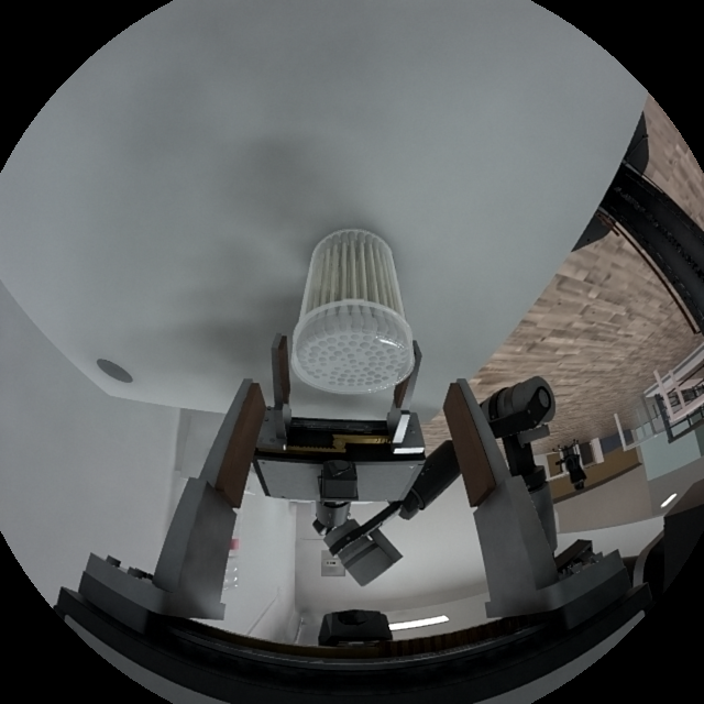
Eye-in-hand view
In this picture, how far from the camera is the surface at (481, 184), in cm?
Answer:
The surface at (481, 184) sits about 11.7 cm away.
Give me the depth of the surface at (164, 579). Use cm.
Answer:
The surface at (164, 579) sits about 3.6 cm away.
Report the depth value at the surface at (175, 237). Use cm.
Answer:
It's 14.1 cm away.
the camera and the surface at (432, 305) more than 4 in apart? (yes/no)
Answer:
Yes
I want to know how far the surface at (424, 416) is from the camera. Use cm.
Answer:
40.0 cm.
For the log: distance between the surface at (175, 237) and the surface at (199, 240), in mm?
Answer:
Looks like 19 mm.
